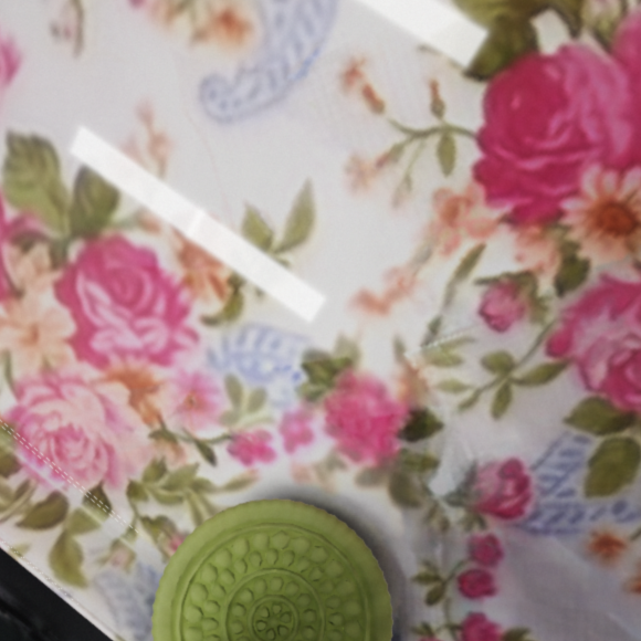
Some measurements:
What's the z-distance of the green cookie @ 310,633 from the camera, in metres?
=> 0.110 metres
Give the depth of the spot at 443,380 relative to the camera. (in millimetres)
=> 118 millimetres
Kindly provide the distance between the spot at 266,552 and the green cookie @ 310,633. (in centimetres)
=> 1.7 centimetres
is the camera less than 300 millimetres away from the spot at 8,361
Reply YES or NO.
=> YES
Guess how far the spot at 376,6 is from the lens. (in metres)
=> 0.112 metres
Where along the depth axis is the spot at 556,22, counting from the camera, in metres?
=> 0.107 metres
